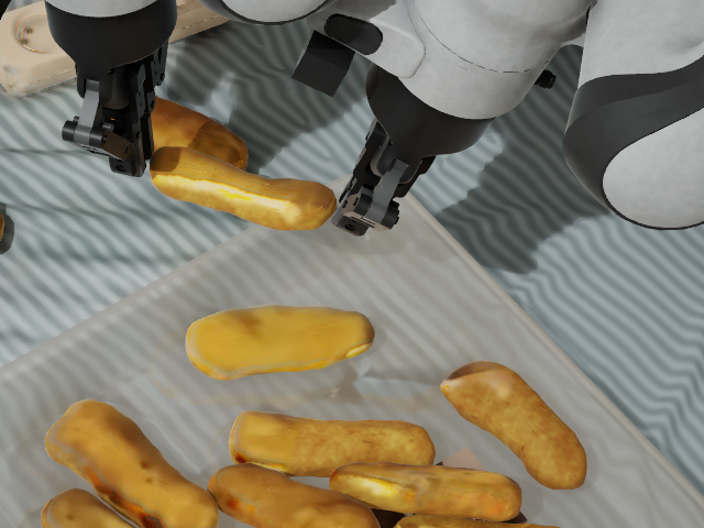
Work out how far the point at (246, 4) is from the camera's viewpoint. A rough figure will do. 3 ft.
Length of the straight line joining the point at (74, 232) and the point at (556, 251)? A rough figure will do. 1 ft.
Please report the distance between the lens and the golden elongated snack at pixel (305, 329). A rough figure will do. 4 ft.
What's the z-distance of the point at (74, 232) from the camera? A rough figure will do. 5 ft.
What distance is the point at (388, 102) from the camera at? A rough figure will do. 4 ft.
